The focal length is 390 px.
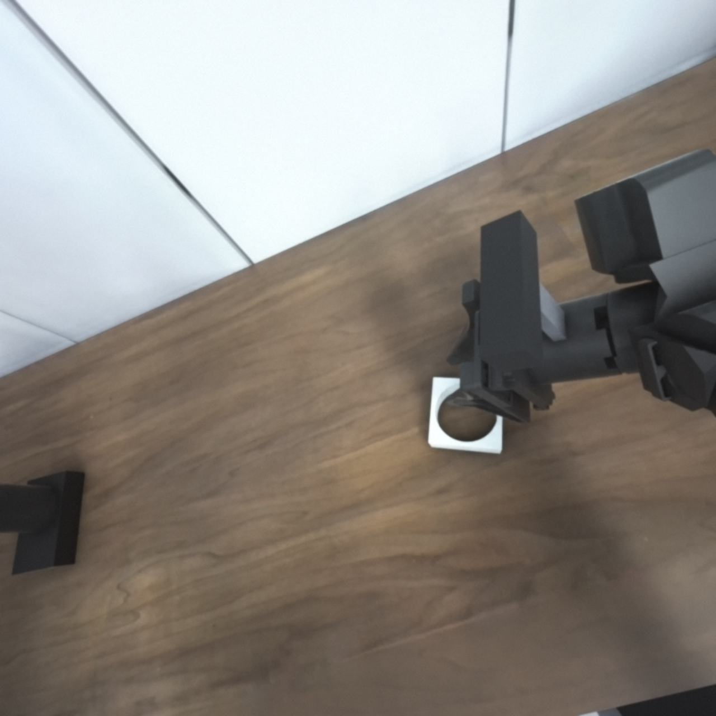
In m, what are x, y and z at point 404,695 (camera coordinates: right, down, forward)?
(0.042, 0.309, 0.358)

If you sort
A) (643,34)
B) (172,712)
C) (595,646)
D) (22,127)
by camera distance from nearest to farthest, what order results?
(595,646) < (22,127) < (172,712) < (643,34)

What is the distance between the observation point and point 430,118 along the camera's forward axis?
0.477 m

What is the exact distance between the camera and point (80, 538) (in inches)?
20.17

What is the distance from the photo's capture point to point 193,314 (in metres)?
0.599

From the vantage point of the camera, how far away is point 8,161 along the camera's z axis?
0.405 meters

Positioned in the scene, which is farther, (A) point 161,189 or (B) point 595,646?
(A) point 161,189

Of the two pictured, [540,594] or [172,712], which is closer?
[540,594]

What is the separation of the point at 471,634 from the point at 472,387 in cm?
25.3

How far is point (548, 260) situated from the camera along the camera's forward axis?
0.470 m

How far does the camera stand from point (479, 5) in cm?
38.6

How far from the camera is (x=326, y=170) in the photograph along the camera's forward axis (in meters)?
0.500

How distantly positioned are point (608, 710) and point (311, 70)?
3.162 ft

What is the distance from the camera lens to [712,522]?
0.341 meters

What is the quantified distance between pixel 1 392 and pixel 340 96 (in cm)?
71.2

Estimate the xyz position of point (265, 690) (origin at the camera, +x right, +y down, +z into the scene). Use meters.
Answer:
(-0.093, 0.333, 0.390)

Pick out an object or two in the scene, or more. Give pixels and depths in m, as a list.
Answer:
- black peg (50, 534): 0.493 m

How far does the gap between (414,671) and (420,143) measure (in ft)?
1.923
